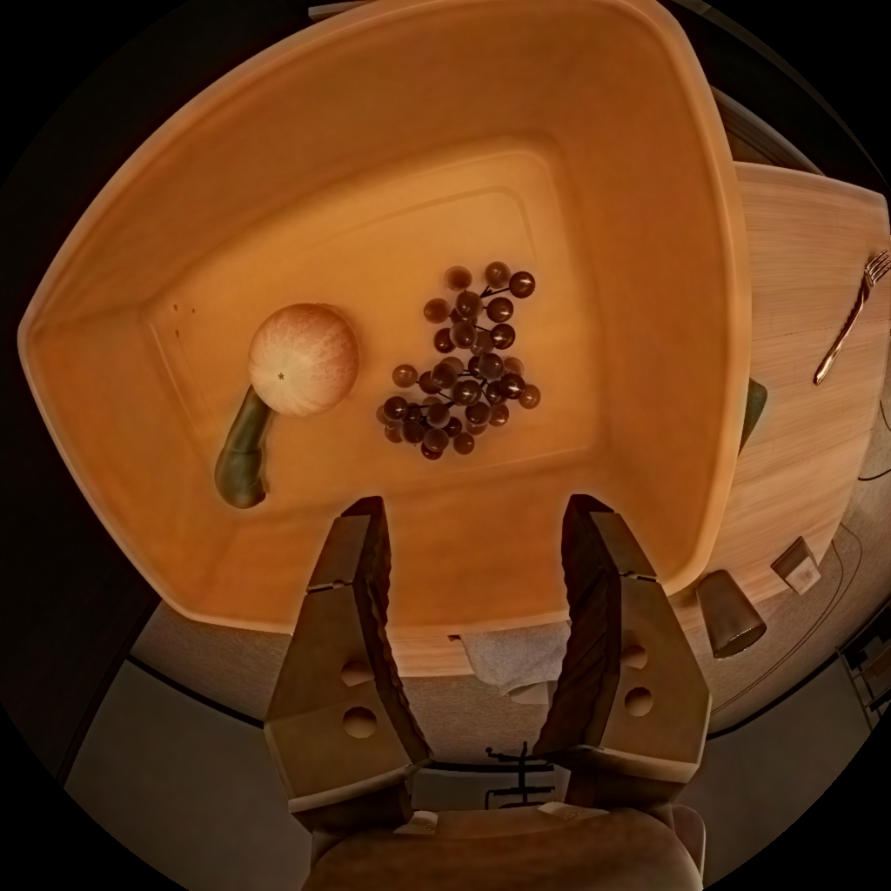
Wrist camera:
How much more must the gripper move forward for its fingers to be level with the apple? Give it in centimeters.
7.9 cm
Distance of the green vegetable from the gripper fingertips? Give it in centimeters.
22.0 cm
Is the apple to the gripper's left or to its right?
Left
Along the gripper's forward direction, how far do the fingertips have left to point (676, 476)? Give it in centimeters.
2.4 cm
How far in front of the tool tip does the dark red grapes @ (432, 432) sit along the tool axis, ignoring sideways offset? Give it in centimeters.
10.4 cm
Current distance from fingertips to the fork? Give it in centimeters.
37.1 cm
